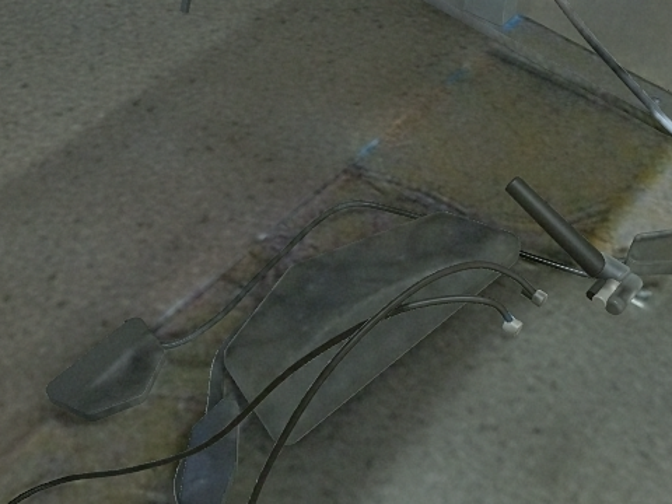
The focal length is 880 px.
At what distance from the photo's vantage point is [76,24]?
1517mm

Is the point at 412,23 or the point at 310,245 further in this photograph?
the point at 412,23

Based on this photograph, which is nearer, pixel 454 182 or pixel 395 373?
pixel 395 373

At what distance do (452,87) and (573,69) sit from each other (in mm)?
194

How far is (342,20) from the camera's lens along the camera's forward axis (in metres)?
1.540

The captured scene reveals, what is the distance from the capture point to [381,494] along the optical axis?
966 mm

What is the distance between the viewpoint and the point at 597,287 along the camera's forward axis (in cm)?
70.9

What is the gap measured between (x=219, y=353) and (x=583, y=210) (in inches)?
21.90

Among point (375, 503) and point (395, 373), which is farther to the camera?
point (395, 373)

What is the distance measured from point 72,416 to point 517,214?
64.8cm

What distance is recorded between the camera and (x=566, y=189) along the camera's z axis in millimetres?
1278

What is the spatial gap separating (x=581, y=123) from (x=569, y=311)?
0.375 meters

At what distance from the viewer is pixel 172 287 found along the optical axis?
1149 millimetres

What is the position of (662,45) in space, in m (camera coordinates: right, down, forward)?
(0.518, -0.327, 1.390)

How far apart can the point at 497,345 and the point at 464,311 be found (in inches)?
2.51

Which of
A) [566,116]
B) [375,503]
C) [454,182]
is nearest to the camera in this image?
[375,503]

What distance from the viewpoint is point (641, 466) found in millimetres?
992

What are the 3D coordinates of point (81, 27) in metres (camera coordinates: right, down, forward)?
(-0.432, -0.382, 1.512)

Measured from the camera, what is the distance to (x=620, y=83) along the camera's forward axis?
1387 mm

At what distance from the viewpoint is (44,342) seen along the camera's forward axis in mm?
1091

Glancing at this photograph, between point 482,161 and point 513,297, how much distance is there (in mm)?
256

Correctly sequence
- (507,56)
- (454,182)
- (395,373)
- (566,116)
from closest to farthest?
(395,373)
(454,182)
(566,116)
(507,56)

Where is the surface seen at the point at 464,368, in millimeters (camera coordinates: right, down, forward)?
(156, 142, 1074)
